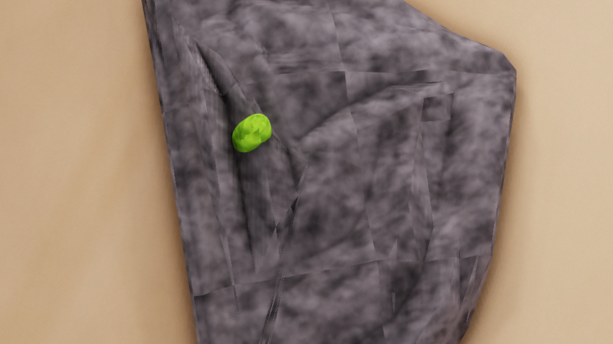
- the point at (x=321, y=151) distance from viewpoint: 58.4 centimetres
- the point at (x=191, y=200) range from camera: 58.9 centimetres
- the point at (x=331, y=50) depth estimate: 59.6 centimetres
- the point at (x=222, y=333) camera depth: 58.0 centimetres
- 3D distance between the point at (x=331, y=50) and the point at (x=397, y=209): 3.6 centimetres
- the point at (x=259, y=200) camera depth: 58.2 centimetres
